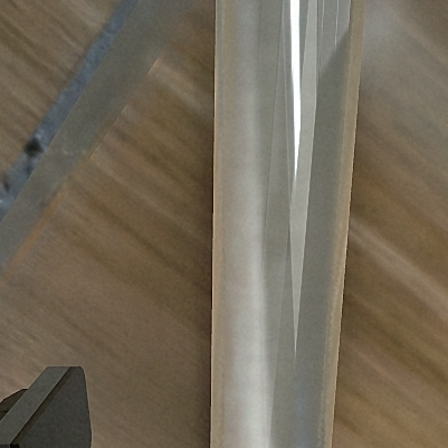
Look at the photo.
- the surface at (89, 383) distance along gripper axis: 0.104 m.
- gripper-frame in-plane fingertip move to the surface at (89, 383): Left 0.076 m / down 0.045 m.
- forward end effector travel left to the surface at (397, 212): 0.105 m.
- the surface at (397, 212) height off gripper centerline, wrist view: Up 0.024 m.
